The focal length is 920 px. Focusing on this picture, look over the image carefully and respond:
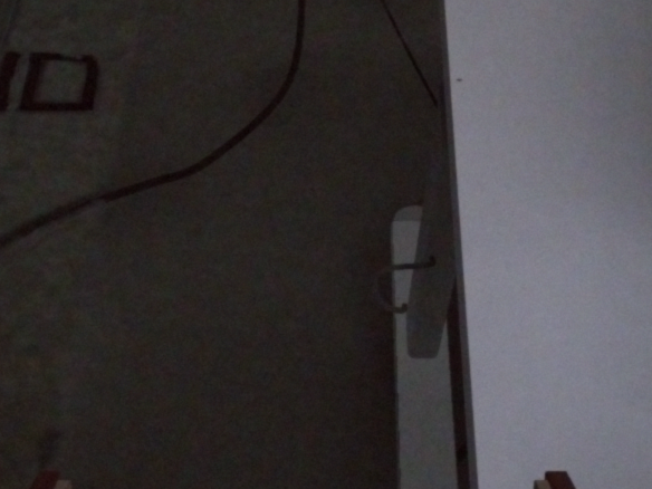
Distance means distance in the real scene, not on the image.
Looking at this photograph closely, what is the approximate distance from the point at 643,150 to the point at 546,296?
0.100 metres

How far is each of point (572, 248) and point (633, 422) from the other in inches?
3.31

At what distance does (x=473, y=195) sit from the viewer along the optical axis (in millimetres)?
427

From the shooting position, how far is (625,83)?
46.7 centimetres

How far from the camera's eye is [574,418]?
36.4cm

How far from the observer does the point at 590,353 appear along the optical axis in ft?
1.249

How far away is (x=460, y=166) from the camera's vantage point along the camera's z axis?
1.431 ft

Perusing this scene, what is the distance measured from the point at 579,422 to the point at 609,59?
20.6 cm

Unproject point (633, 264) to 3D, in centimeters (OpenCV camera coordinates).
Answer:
(13.6, 0.9, 40.6)

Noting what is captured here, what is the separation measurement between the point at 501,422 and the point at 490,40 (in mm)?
216

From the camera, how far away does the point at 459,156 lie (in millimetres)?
440

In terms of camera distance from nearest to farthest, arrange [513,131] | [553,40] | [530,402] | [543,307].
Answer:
[530,402] < [543,307] < [513,131] < [553,40]

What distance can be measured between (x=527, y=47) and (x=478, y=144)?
73 mm

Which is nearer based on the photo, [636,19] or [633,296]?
[633,296]

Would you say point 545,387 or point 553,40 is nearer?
point 545,387

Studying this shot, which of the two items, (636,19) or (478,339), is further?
(636,19)

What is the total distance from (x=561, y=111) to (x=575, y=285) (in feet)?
0.334

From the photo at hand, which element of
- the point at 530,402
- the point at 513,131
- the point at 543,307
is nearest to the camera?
the point at 530,402

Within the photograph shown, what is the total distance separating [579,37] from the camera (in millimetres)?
486

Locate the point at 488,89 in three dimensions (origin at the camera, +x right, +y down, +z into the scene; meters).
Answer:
(0.082, -0.078, 0.464)

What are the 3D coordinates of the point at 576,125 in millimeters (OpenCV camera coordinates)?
(123, -58, 451)

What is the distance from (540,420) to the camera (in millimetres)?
364

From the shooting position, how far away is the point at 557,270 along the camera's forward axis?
404mm
